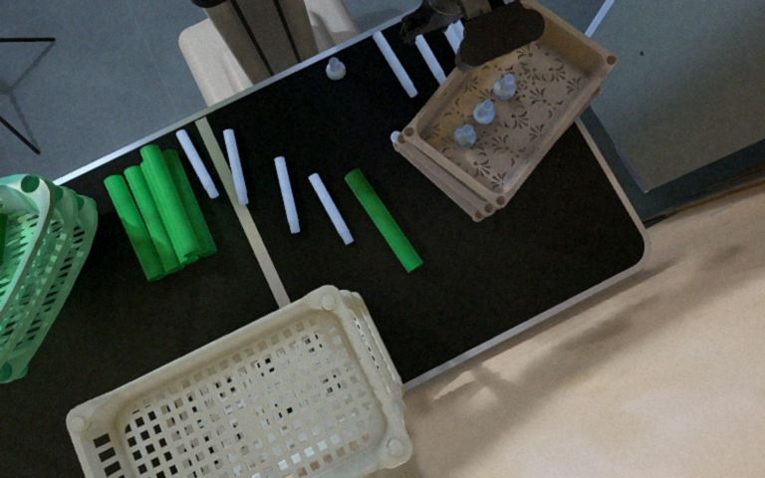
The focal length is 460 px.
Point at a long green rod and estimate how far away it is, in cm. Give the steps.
Location: (133, 181)
Edges: (130, 167), (176, 271)
Size in pixels = √((176 − 130)² + (271 − 167)²) = 114 px
True size ≈ 19.6 cm
Depth = focal length × true size / size in pixels = 460 × 19.6 / 114 = 79.1 cm
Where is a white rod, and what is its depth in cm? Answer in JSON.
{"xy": [429, 59], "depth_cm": 82.4}
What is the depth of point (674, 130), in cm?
129.6
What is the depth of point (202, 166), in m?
0.81
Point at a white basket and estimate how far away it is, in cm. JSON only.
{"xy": [187, 365], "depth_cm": 45.3}
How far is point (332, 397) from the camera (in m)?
0.45
